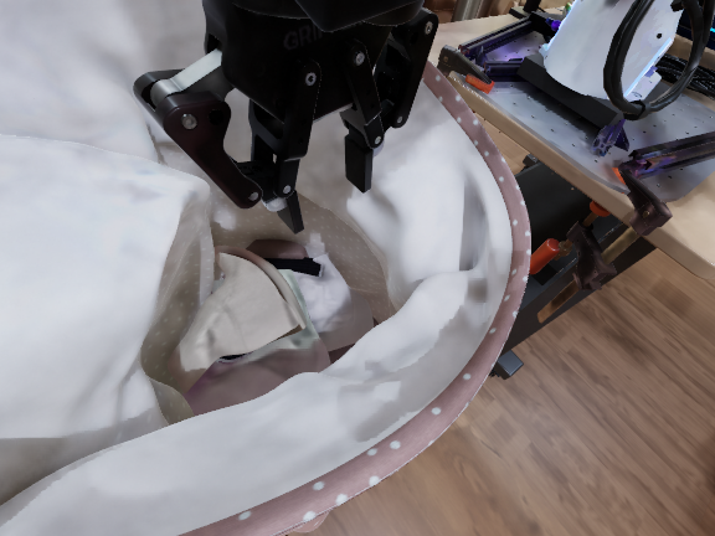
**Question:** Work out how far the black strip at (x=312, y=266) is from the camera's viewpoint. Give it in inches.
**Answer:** 20.4

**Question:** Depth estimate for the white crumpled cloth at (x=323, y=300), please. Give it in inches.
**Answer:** 18.6

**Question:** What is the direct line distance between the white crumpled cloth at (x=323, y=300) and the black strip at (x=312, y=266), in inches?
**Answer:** 2.8

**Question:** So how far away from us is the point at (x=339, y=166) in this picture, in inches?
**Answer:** 13.9

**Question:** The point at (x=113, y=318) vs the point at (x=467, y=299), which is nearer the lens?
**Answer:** point at (x=113, y=318)

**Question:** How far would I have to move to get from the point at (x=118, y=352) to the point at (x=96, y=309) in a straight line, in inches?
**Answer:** 1.4

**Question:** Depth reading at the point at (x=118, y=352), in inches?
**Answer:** 7.9

